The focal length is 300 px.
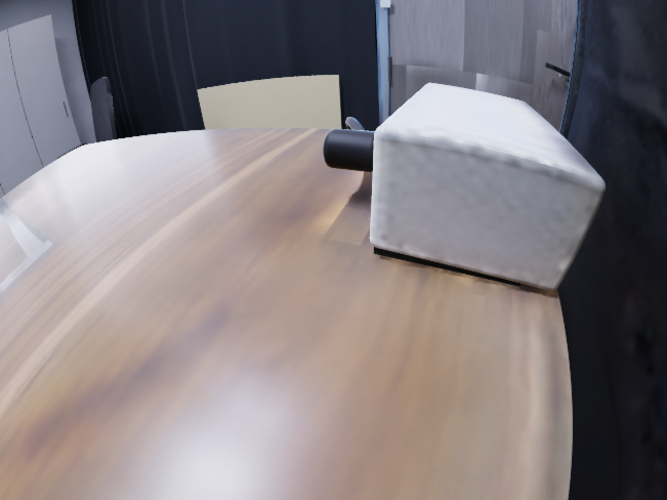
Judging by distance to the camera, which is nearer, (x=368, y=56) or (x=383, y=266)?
(x=383, y=266)

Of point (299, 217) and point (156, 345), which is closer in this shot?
point (156, 345)

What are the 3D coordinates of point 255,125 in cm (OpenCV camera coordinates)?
(-43.5, -70.0, 152.6)

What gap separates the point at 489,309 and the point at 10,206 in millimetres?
519

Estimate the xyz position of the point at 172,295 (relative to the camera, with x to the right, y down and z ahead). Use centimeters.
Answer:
(-5.8, 1.6, 9.6)

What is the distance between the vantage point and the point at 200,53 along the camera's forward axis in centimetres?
138.2

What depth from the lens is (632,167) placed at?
0.114 metres

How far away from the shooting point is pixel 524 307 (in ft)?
0.271

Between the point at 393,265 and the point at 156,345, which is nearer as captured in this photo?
the point at 156,345

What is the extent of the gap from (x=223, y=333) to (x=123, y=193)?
170 millimetres

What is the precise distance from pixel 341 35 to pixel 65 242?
1372 millimetres

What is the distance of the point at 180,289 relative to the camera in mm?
98

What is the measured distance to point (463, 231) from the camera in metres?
0.085

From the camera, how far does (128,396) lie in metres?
0.064

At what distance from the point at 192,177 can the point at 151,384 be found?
0.494 feet

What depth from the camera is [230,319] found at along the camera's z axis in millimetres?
87

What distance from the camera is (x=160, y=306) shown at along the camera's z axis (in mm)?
92

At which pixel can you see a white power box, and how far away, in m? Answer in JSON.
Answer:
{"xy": [496, 182], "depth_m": 0.072}
